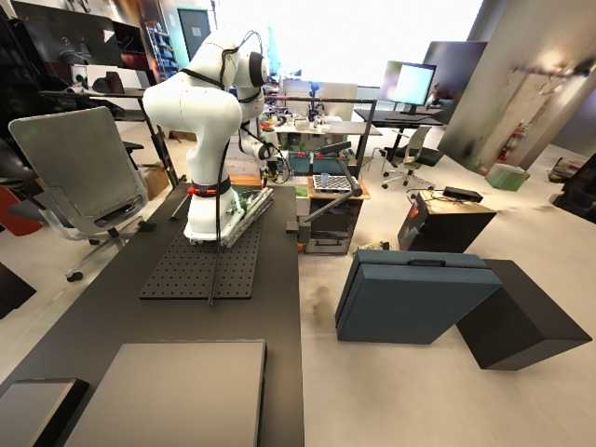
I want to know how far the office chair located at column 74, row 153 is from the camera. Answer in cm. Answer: 96.0
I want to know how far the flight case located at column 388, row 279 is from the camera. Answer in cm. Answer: 76.9
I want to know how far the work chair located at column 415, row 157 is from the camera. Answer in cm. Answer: 212.3
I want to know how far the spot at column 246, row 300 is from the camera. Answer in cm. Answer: 56.5
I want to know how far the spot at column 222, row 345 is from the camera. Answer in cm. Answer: 42.6
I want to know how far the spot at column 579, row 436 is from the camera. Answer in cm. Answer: 90.1
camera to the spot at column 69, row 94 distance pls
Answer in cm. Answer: 155.3
